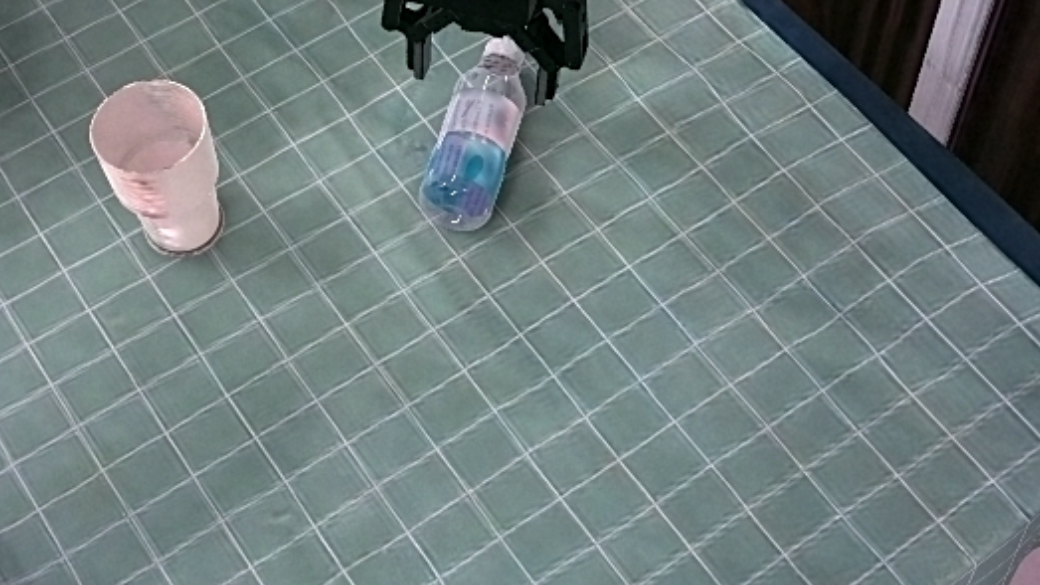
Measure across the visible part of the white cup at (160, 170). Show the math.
Real size: about 7.5 cm
Endpoints: (115, 193), (212, 144)
Size in pixels = sqrt((212 - 115)^2 + (193 - 144)^2) = 109 px
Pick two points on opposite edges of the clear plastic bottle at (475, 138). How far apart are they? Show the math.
Real size: about 14.4 cm
Endpoints: (446, 228), (503, 56)
Size in pixels = sqrt((503 - 446)^2 + (228 - 56)^2) = 181 px
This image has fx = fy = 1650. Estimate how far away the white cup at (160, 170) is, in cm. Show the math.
Distance from the camera = focal length * real size / size in pixels = 1650 * 7.5 / 109 = 113.5 cm
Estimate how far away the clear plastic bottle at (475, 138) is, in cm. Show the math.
Distance from the camera = focal length * real size / size in pixels = 1650 * 14.4 / 181 = 131.3 cm
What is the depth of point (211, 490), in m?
1.115
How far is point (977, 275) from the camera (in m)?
1.215
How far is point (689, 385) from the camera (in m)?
1.163
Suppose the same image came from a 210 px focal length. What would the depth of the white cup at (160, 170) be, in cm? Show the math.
Distance from the camera = focal length * real size / size in pixels = 210 * 7.5 / 109 = 14.4 cm
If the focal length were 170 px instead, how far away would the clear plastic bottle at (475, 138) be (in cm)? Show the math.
Distance from the camera = focal length * real size / size in pixels = 170 * 14.4 / 181 = 13.5 cm
